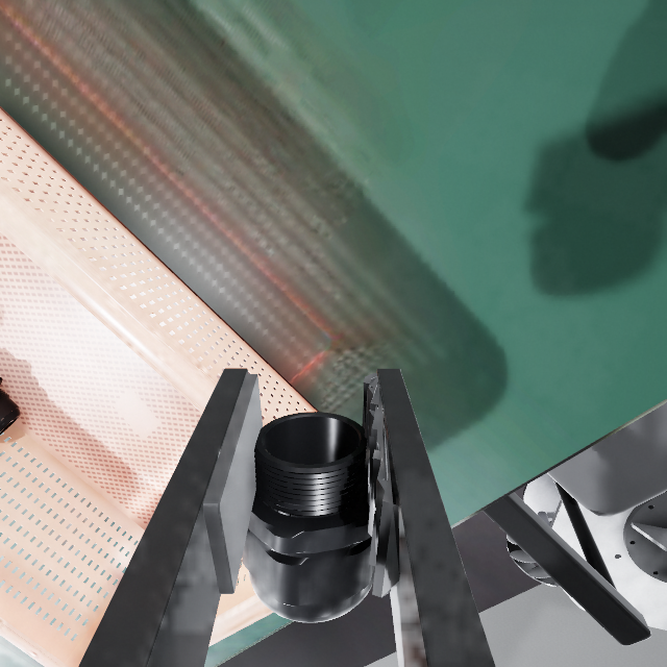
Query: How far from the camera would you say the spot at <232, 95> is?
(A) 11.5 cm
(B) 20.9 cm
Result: B
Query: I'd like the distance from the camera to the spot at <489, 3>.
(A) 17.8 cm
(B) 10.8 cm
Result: A
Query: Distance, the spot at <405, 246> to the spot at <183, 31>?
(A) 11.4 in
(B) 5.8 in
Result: B
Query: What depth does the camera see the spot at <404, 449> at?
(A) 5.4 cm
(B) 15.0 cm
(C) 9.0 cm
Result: C
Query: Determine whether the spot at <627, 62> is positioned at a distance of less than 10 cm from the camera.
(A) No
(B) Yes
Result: A
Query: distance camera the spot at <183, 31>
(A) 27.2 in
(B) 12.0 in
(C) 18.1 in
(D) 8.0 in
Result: D
